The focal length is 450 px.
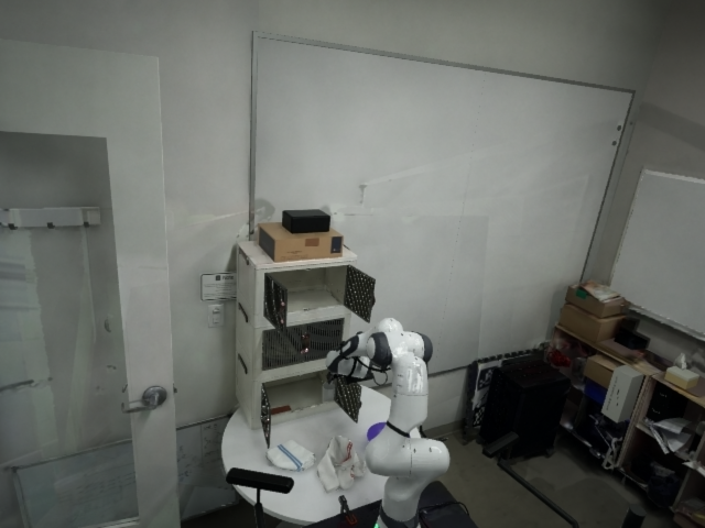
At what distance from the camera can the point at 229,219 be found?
80.18 inches

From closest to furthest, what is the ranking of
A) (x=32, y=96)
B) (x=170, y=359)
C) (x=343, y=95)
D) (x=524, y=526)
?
(x=32, y=96)
(x=170, y=359)
(x=343, y=95)
(x=524, y=526)

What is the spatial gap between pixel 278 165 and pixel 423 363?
114.0 centimetres

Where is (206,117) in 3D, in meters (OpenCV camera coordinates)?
(-0.594, -0.598, 1.849)

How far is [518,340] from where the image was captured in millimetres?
3266

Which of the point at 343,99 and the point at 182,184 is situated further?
the point at 343,99

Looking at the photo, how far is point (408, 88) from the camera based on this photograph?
2.196 m

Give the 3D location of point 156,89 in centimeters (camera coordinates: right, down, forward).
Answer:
(-64.0, -57.1, 148.7)

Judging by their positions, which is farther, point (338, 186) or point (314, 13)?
point (338, 186)

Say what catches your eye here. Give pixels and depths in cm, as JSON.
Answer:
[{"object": "cardboard box", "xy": [286, 246], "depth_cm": 185.3}, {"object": "black case", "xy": [311, 219], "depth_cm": 192.6}, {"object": "white towel", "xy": [283, 453], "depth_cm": 192.4}, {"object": "cabinet tier", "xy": [323, 289], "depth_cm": 233.2}]

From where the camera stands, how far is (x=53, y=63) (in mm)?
1376

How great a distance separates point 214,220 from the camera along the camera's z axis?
6.586ft

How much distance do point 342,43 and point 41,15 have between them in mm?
1109

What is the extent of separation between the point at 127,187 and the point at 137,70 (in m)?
0.380

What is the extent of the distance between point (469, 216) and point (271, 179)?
121.5 cm

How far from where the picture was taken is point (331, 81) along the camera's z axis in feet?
6.615

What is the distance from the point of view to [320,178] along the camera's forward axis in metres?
2.151

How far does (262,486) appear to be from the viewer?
1.145 m
